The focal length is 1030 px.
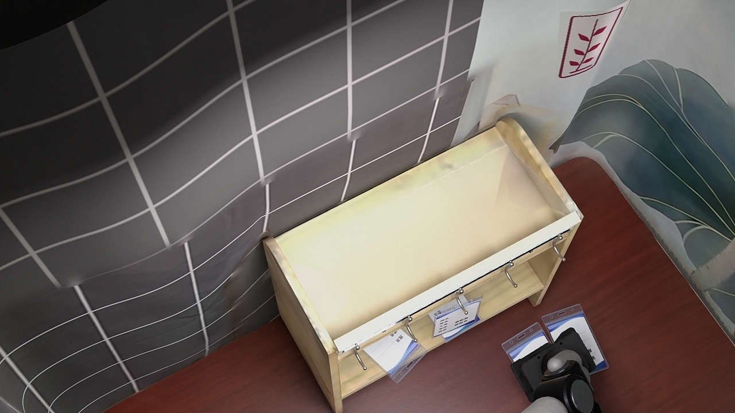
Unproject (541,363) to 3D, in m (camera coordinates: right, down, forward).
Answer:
(0.258, 0.233, 1.530)

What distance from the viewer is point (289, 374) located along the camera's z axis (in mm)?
1678

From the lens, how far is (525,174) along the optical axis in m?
1.481

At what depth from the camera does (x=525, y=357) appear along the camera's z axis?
1.552 metres

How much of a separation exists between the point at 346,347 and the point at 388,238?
0.190 metres

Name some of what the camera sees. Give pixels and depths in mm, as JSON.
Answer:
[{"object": "light wooden rack", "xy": [483, 233], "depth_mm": 1442}]

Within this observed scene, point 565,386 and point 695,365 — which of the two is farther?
point 695,365

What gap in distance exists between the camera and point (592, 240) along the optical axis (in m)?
1.781

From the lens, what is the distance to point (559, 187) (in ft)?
4.642

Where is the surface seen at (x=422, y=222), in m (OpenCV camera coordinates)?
(0.077, 0.023, 1.448)

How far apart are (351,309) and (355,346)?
76 millimetres

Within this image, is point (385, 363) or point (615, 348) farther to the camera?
point (615, 348)

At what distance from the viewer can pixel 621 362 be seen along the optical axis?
169.2cm

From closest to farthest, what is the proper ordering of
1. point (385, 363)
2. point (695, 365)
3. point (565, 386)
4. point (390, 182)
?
point (565, 386) < point (390, 182) < point (385, 363) < point (695, 365)

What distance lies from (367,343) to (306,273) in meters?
0.129

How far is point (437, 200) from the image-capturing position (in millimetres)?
1462

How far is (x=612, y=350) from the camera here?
170.0 centimetres

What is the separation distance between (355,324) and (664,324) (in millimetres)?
612
